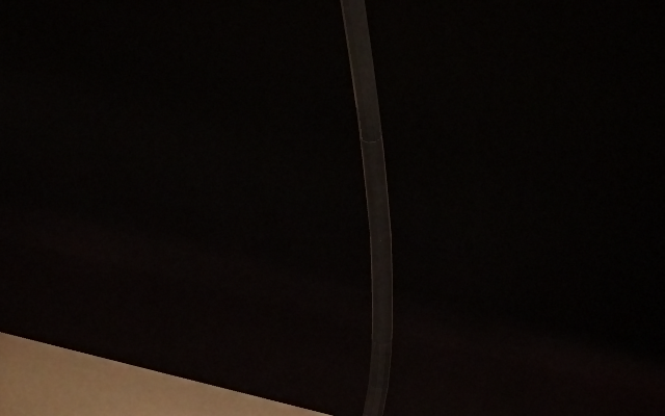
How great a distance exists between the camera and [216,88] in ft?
1.811

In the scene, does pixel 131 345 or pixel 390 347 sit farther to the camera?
pixel 131 345

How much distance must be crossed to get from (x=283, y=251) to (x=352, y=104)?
0.089 meters

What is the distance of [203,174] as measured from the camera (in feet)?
1.936

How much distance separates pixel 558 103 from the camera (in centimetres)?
51.2

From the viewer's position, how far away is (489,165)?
54.3cm

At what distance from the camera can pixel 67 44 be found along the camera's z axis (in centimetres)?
55.6

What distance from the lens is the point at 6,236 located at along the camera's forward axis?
0.657m

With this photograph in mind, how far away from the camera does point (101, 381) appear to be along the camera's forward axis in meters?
0.553

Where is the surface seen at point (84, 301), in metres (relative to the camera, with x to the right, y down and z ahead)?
(-0.092, 0.034, 0.678)

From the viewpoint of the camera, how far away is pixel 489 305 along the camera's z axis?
0.602 m

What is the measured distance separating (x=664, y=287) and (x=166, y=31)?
0.172 metres

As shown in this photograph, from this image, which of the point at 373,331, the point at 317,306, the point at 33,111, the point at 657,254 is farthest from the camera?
the point at 317,306

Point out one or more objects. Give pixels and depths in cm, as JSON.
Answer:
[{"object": "black cord", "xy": [378, 339], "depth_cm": 51.6}]

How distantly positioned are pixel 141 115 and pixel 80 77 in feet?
0.074

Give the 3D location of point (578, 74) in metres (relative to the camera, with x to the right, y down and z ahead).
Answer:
(0.067, -0.036, 0.500)

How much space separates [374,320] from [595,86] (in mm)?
89

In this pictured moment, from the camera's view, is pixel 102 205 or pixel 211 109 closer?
pixel 211 109
